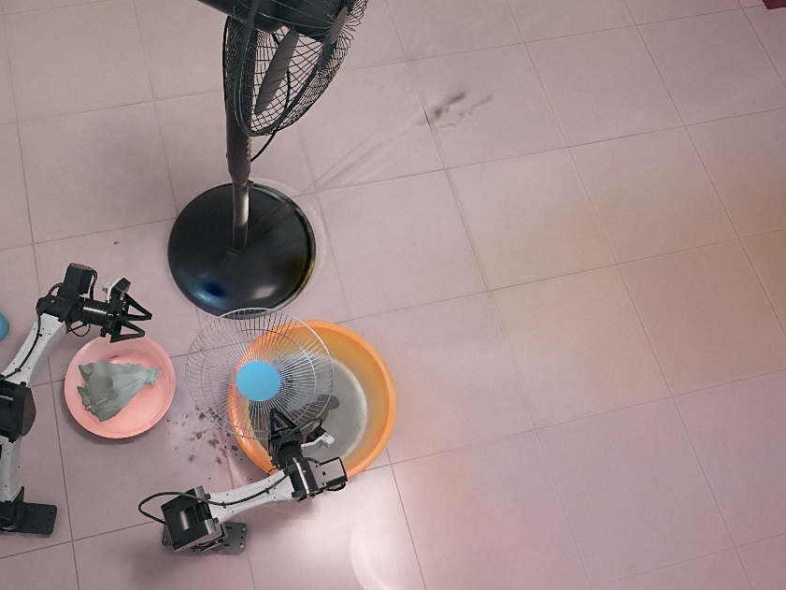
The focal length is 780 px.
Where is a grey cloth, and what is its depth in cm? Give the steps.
Pixel: (120, 386)
Endpoints: (115, 415), (120, 363)
Size in pixels = sqrt((120 - 115)**2 + (415 - 363)**2) = 52 px
Physical size ~ 13.2 cm
Depth = focal length * physical size / size in pixels = 780 * 13.2 / 52 = 198.0 cm
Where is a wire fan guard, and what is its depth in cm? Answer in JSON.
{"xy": [250, 381], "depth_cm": 185.0}
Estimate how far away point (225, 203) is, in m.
2.189
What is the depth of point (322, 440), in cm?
173.2
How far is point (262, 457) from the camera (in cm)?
186.1
